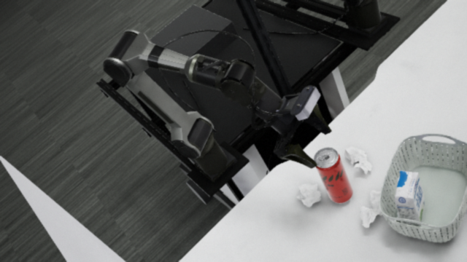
Operator: What width must the gripper clear to close on the drink can @ column 335, row 180? Answer in inches. Roughly is fine.
Robot: Close to 2 in.
Operator: How much distance separates the camera from the crumpled white tissue @ column 307, row 193? Answer in inches. Roughly is fine.
Robot: 45 in, roughly.
Operator: What depth does the camera see the crumpled tissue @ column 365, row 215 at? Answer in inches. Roughly is fine.
Robot: That's 41 in.
